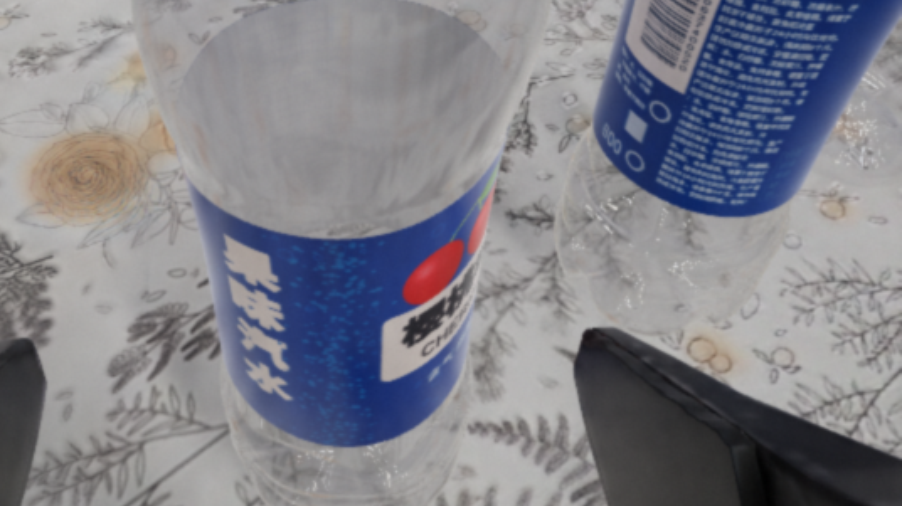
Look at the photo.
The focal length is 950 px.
How far to the left or right of where the gripper is pointing is the spot at pixel (813, 305) (mm)? Count left as positive.
=> -157
How far apart are the jaw tips and the clear plastic bottle near (295, 79) (mm)?
=> 45
What's the forward offset of the spot at pixel (813, 305) from the fingertips along the tool axis (mm)?
=> 87
